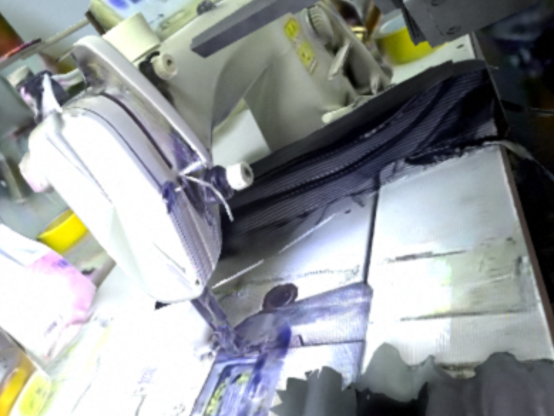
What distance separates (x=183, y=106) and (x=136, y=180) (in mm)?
79

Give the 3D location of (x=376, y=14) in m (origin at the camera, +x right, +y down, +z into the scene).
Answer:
(0.206, -0.408, 1.005)

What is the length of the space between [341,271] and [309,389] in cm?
11.2

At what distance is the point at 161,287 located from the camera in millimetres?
315

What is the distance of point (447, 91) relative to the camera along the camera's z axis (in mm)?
435

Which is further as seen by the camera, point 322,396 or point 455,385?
point 322,396

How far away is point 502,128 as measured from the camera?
434 mm

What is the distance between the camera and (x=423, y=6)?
0.178m

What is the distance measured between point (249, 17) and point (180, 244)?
141mm

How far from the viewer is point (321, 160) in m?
0.469

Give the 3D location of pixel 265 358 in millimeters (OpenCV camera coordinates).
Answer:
(-10, 111, 348)

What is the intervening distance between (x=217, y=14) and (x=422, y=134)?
221 millimetres

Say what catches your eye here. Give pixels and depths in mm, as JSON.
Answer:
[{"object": "brown thread cone", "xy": [3, 36], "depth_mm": 591}, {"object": "black folded fabric", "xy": [362, 117], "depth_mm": 481}, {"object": "yellow tape roll", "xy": [9, 379], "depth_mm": 421}, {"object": "stitch length dial", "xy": [314, 16], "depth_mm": 559}]

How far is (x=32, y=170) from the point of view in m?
0.284

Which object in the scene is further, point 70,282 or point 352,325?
point 70,282

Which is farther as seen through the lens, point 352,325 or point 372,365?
point 352,325

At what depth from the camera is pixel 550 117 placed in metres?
0.913

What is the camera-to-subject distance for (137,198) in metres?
0.271
